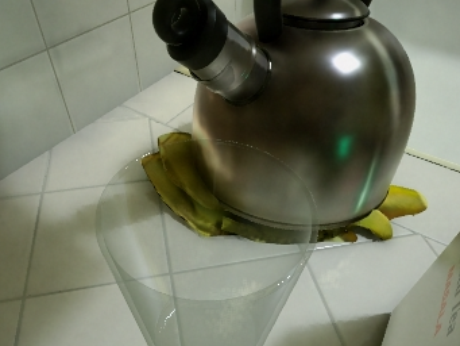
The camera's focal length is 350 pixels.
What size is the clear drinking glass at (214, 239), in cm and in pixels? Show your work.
Actual span ≈ 9.9 cm
Opposite edges: (167, 144), (264, 341)
Span in the image = √((264 - 167)² + (341 - 144)²) = 220 px
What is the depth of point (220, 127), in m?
0.262
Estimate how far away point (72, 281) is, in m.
0.266
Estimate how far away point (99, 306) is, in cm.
25.3
